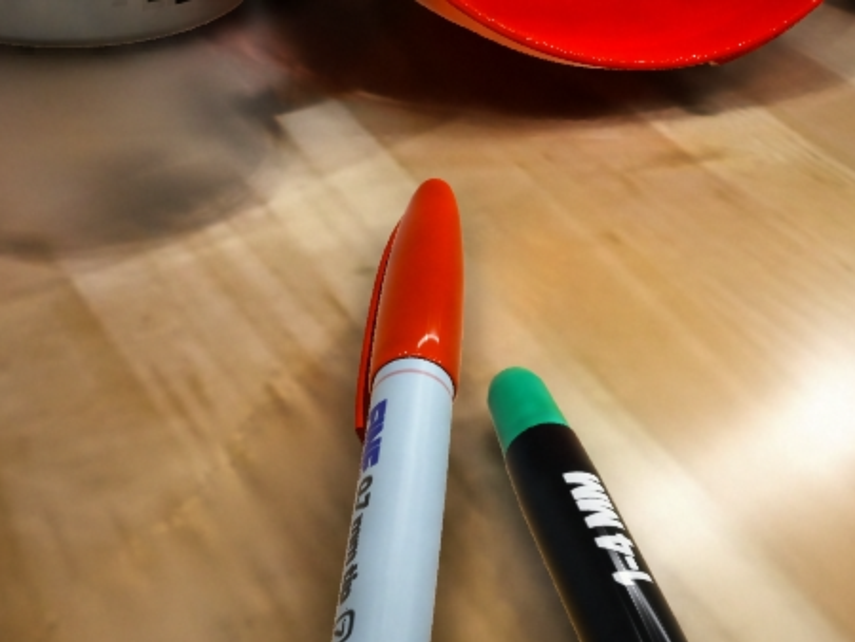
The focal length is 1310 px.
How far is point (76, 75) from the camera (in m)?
0.257
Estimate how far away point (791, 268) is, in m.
0.217
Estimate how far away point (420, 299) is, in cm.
17.9
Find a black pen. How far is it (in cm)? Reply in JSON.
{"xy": [534, 430], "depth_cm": 16.0}
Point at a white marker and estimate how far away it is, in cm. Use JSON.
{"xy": [401, 593], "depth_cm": 13.7}
